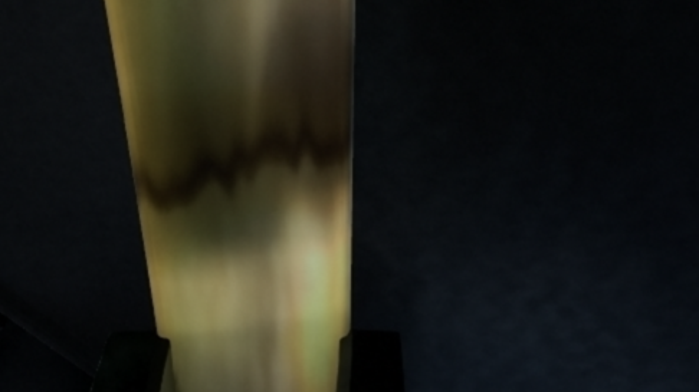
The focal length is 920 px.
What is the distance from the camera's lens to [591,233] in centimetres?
21.7

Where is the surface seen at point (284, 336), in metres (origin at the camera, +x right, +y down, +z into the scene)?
(-0.007, 0.015, 0.097)

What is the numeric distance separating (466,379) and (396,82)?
0.341ft

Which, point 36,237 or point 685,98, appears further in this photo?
point 36,237

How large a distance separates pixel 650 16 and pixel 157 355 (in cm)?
12.4

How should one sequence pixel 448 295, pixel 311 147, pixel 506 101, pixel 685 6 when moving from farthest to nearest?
pixel 448 295, pixel 506 101, pixel 685 6, pixel 311 147

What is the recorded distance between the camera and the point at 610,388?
0.836 feet

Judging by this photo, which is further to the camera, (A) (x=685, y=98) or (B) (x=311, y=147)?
(A) (x=685, y=98)

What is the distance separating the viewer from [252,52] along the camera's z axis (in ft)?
0.27

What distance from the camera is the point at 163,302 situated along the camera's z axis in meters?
0.10

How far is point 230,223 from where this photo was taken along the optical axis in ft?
0.29

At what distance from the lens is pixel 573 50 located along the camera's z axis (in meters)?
0.18

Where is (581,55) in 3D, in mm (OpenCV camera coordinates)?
(47, -28, 186)

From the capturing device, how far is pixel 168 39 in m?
0.08

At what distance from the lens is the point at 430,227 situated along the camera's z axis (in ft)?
0.74

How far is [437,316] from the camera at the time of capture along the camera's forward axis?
24.7 cm

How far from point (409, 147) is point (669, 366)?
0.319 ft

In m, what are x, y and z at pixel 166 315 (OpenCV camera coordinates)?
(-0.019, 0.012, 0.096)

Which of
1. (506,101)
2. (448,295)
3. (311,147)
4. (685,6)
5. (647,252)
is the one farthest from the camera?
(448,295)

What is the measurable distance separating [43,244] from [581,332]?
149mm

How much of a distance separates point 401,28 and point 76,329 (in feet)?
0.50

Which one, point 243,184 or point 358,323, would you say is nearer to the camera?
point 243,184
